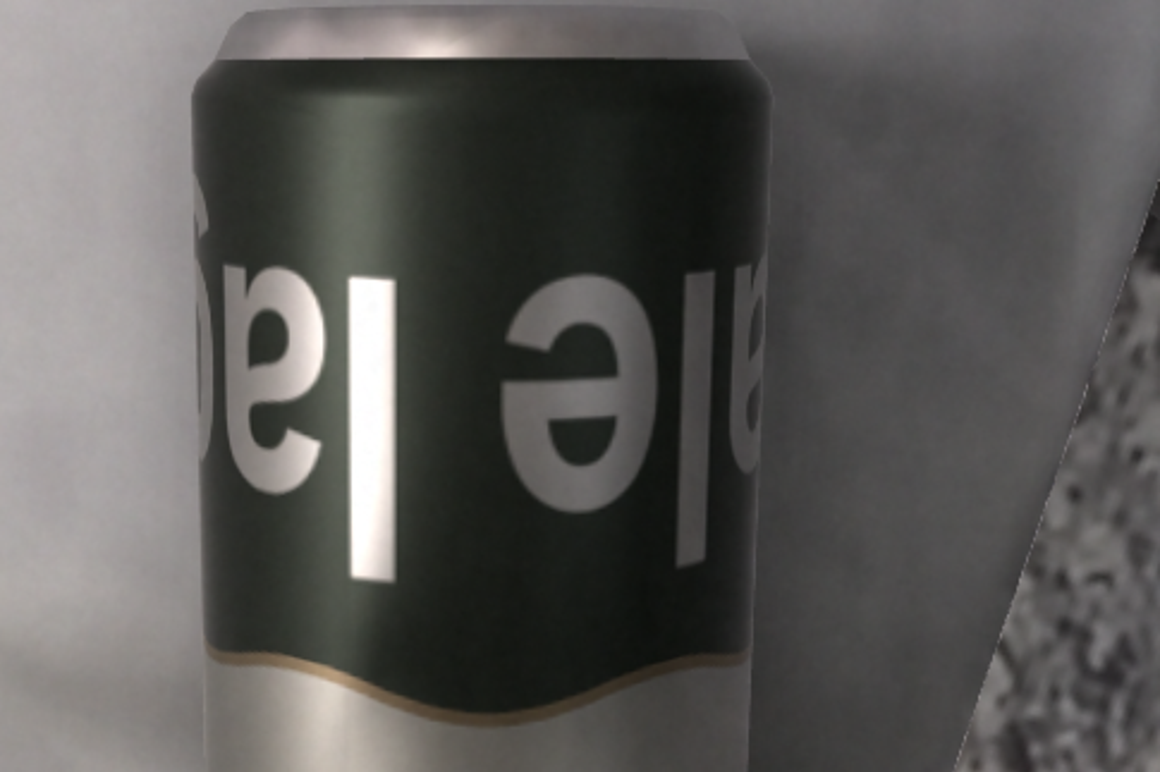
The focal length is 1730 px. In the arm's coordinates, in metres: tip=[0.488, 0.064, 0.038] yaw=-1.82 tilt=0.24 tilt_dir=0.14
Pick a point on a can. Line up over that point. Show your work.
Can: pixel (462, 663)
Going straight down, the gripper lands at: (510, 589)
Gap right in the image ≈ -0.003 m
Gap up in the image ≈ -0.007 m
Image right, in the arm's axes = (cos(yaw), sin(yaw)) = (cos(-1.82), sin(-1.82)) = (-0.247, -0.969)
Image up, in the arm's axes = (-sin(yaw), cos(yaw)) = (0.969, -0.247)
Move = gap right * image right + gap up * image up = -0.003 * (-0.247, -0.969) + (-0.007) * (0.969, -0.247) = (-0.006, 0.005) m
Target = tip + move = (0.488, 0.064) + (-0.006, 0.005) = (0.482, 0.069) m
Distance to move = sqrt((-0.006)^2 + 0.005^2) = 0.008 m
Already lined up (within 0.02 m)? 0.008 < 0.02, so yes
